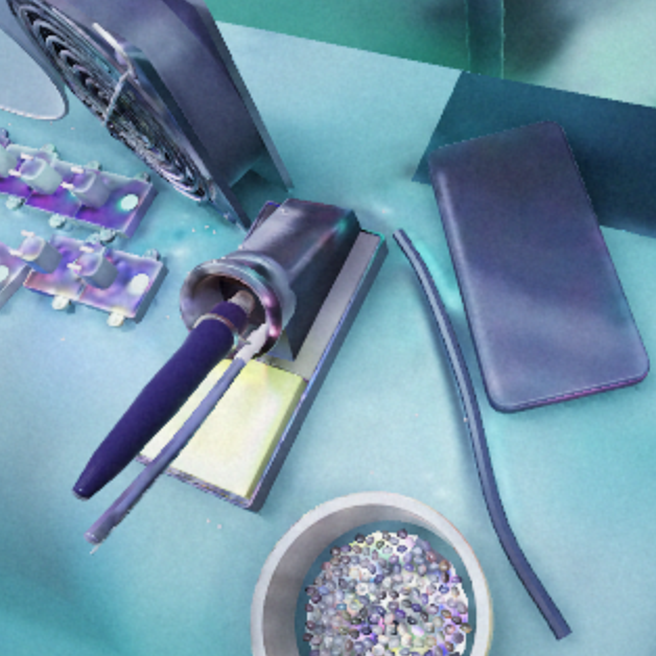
Q1. Can you tell how far the phone seen at (508, 203) is from the camera? I need it in centimeters. Reply in plain English.
A1. 33.1 centimeters, roughly.

Q2. Give me the range from the camera to the cylinder seen at (272, 631). I need it in centimeters. Reply in plain English.
A2. Around 24.9 centimeters.

Q3. From this photo, how wide is the phone seen at (508, 203)? I need it in centimeters. Reply in plain English.
A3. About 7.5 centimeters.

